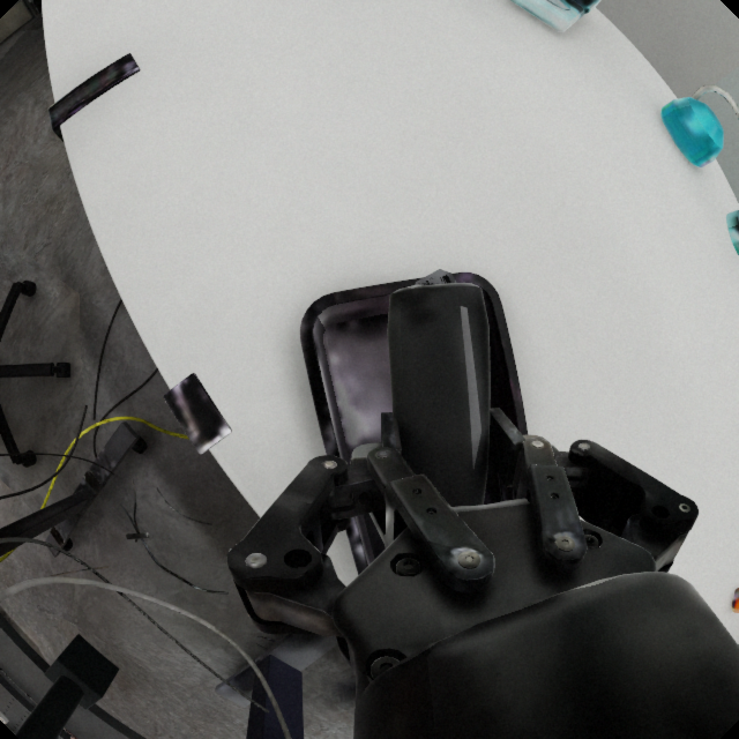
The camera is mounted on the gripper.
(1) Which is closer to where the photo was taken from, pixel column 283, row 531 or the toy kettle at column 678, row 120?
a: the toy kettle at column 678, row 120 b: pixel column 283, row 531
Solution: b
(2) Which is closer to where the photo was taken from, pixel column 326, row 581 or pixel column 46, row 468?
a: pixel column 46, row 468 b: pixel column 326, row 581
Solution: b
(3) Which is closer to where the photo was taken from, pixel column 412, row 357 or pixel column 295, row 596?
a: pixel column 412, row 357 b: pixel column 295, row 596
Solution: b
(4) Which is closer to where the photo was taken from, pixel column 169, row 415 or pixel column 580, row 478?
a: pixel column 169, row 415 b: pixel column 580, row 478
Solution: b
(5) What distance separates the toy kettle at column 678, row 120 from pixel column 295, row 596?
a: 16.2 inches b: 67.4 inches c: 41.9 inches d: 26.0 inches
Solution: d
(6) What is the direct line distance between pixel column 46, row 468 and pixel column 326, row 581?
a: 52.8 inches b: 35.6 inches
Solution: a
